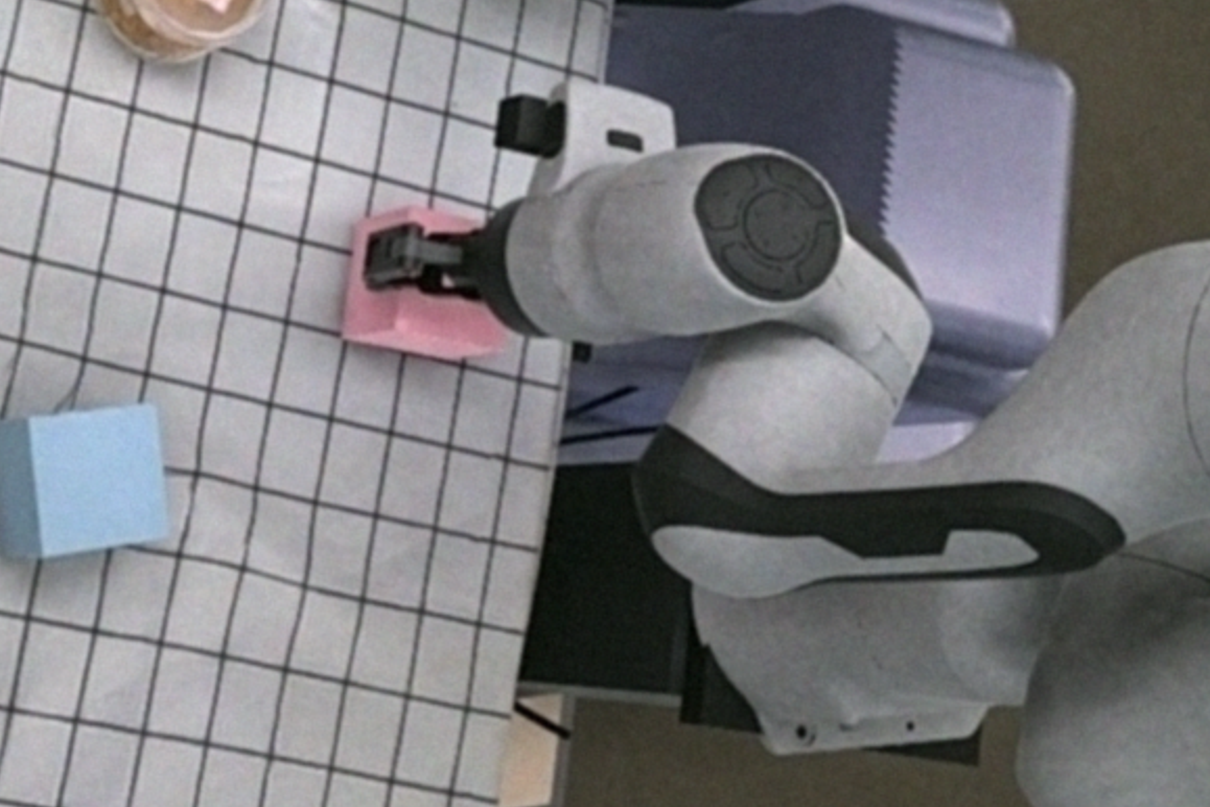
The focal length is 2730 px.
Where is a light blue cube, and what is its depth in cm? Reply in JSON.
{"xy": [95, 486], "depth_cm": 139.8}
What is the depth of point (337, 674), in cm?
151.8
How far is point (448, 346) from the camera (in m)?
1.518
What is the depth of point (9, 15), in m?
1.494
